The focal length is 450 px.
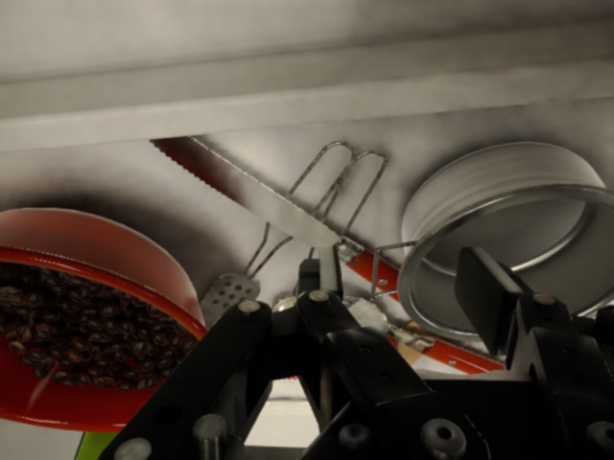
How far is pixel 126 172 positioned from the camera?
19.8cm

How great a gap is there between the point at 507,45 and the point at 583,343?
9.2cm

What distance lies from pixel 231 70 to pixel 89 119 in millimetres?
48

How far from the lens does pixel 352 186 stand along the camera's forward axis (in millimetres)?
202

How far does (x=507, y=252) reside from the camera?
22.9cm

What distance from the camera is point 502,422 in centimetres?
8.4

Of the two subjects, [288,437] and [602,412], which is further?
[288,437]

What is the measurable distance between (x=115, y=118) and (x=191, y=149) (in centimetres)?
4.1

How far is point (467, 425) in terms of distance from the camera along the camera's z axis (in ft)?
0.233

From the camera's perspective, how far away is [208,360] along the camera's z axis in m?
0.097

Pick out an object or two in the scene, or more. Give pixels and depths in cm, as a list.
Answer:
- red bowl (24, 235): 17.0 cm
- red handled knife (264, 208): 20.4 cm
- slotted turner (217, 308): 26.3 cm

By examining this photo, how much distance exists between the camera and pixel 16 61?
15.8cm

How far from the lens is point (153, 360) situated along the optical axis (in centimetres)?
26.1

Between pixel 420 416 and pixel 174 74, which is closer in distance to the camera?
pixel 420 416

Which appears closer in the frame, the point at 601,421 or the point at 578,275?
the point at 601,421

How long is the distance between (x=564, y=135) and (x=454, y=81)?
77 millimetres

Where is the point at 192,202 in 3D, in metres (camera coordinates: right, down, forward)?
(-0.053, -0.013, 0.210)

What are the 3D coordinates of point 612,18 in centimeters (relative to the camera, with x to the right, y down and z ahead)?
(9.6, -6.6, 14.1)
